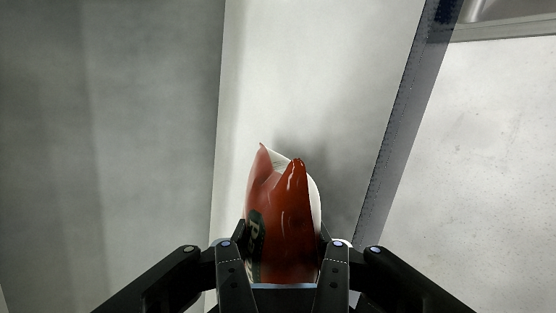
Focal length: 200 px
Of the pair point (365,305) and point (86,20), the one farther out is point (365,305).
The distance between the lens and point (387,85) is 156 millimeters.
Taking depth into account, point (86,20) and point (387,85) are 375 millimeters apart.
